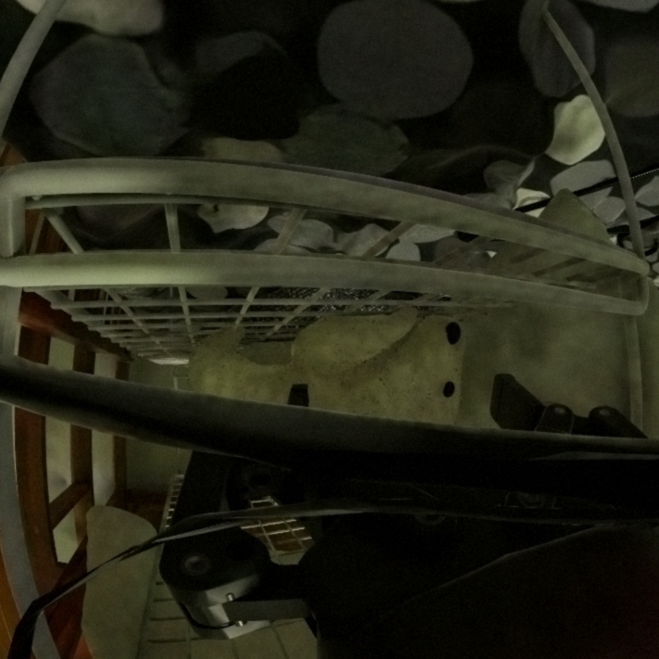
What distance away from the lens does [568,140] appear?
22.8 centimetres

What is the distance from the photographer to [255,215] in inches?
15.92

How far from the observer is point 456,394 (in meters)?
0.20

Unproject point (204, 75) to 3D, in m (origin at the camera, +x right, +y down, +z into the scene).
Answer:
(-0.080, -0.161, 0.182)

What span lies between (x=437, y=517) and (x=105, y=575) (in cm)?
24.1

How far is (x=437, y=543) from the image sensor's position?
63 mm

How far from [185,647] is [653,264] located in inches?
27.64

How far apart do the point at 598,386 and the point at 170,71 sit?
292mm

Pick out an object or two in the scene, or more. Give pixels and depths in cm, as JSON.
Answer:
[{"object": "white wire shelf rack", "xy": [384, 273], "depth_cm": 7.2}]

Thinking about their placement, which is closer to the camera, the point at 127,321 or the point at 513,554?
the point at 513,554

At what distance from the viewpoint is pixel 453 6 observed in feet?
0.43

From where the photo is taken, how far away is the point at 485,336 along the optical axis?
21.8 centimetres

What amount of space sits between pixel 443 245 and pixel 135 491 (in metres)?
1.29

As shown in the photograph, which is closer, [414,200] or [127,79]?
[414,200]

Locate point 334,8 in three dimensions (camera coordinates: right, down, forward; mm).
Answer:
(2, -173, 142)

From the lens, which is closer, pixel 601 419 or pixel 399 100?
pixel 601 419

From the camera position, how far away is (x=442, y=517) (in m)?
0.07

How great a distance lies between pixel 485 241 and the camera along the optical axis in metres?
0.09
